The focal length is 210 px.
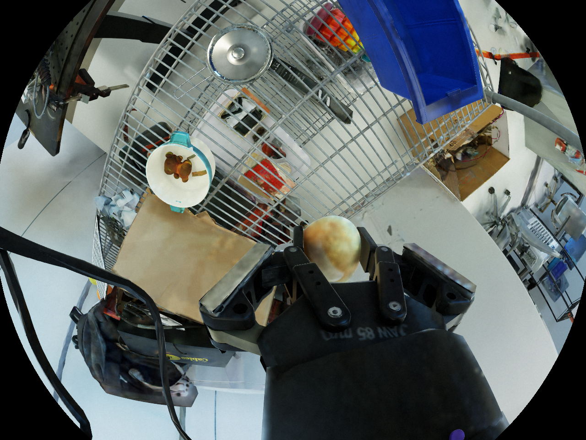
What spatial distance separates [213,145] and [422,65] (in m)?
0.743

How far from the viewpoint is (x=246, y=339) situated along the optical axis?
7.1cm

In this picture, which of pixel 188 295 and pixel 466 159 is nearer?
pixel 188 295

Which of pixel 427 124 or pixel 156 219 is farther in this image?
pixel 427 124

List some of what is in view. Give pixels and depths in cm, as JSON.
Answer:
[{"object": "silver pot lid", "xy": [227, 56], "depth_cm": 21.7}]

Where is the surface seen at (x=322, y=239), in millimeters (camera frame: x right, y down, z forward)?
(19, 13, 135)

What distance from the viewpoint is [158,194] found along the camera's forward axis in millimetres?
324

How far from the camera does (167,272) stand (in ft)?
1.136

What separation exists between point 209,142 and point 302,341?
2.697 feet

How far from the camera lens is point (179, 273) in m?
0.362

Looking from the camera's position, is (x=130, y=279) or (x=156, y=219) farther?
(x=156, y=219)

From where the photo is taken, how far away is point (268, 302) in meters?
0.476

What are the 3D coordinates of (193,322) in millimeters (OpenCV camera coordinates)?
(-236, 244, 406)

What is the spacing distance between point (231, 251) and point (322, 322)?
16.15 inches

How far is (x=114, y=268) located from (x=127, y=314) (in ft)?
0.395

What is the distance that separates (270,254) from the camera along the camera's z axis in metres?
0.116

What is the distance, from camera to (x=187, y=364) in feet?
1.744

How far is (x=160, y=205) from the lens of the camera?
376 mm
